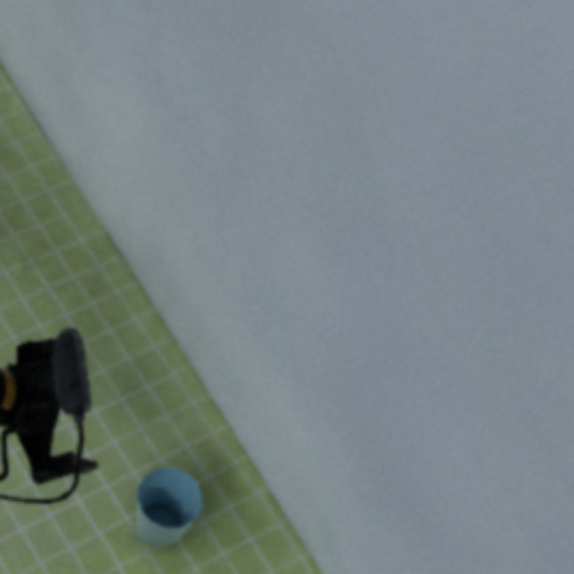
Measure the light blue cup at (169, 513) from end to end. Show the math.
True span ≈ 8.8 cm
Edge pixels: (169, 467), (169, 543)
Span in pixels = 543 - 467 = 76 px
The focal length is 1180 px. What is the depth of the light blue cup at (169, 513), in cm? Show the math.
Depth = focal length × true span / span in pixels = 1180 × 8.8 / 76 = 136.6 cm
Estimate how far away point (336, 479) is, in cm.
129.1
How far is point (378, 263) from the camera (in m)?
1.06
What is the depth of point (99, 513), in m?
1.41
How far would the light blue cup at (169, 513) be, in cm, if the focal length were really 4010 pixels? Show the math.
Depth = focal length × true span / span in pixels = 4010 × 8.8 / 76 = 464.3 cm
